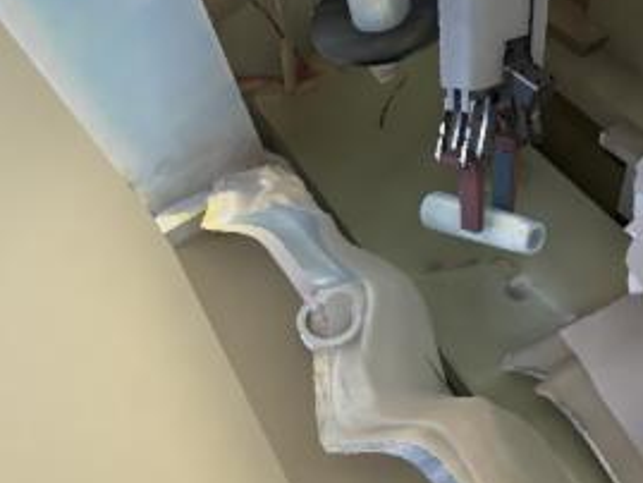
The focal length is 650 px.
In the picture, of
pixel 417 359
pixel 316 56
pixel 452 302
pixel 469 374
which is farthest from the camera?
pixel 316 56

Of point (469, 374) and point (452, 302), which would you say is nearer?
point (469, 374)

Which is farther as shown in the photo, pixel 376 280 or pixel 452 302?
pixel 452 302

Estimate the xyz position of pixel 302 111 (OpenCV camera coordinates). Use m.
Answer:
(-0.026, -0.168, 0.917)

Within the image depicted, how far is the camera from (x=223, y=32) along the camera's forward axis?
929 millimetres

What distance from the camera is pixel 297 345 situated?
563mm

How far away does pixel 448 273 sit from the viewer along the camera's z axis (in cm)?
71.1

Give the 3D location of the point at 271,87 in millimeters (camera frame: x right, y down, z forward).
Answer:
(-71, -208, 961)

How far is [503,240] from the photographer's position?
0.570 meters

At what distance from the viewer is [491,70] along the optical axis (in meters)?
0.521

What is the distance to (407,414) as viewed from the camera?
0.473 meters

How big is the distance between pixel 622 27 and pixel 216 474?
69.74 inches

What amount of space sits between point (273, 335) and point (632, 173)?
1.244 ft

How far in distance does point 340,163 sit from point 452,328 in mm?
277

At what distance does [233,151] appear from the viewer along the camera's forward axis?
2.156 feet

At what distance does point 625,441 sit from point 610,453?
0.017 m

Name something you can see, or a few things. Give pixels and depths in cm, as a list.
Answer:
- tan overlock machine (625, 37): 67.5 cm
- pale blue thread cone (498, 221): 57.5 cm

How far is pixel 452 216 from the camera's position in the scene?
0.610 metres
